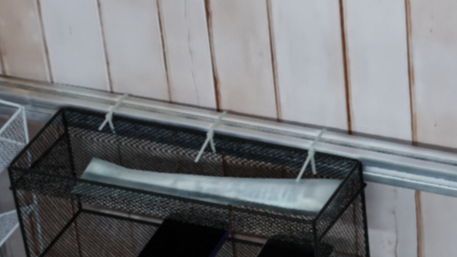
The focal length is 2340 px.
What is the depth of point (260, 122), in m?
2.287
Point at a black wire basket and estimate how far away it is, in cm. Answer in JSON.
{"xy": [42, 172], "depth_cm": 226.5}
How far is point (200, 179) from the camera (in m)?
2.258
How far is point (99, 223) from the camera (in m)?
2.405
